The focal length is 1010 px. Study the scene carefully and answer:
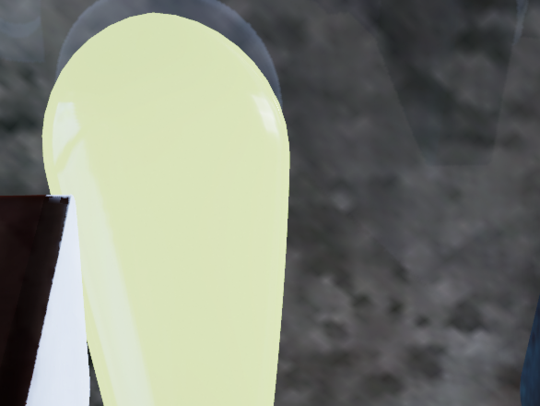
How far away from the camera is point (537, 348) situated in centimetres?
8.3

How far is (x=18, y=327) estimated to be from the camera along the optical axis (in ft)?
0.20

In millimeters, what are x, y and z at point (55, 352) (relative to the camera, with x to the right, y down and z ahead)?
(-14, 10, 66)

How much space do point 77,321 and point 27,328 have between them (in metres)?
0.02

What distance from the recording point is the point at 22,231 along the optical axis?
7.0 cm

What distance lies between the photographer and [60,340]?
6.9cm

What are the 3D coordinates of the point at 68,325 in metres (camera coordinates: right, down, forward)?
(-0.015, 0.009, 0.073)

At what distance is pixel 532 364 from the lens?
8.5cm

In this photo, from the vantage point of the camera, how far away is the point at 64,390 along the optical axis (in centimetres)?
7.1

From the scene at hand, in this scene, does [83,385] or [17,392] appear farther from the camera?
[83,385]

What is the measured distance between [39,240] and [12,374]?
0.01 meters

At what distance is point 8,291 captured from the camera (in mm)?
64

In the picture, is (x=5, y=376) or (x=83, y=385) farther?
(x=83, y=385)

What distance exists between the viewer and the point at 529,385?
0.09 metres
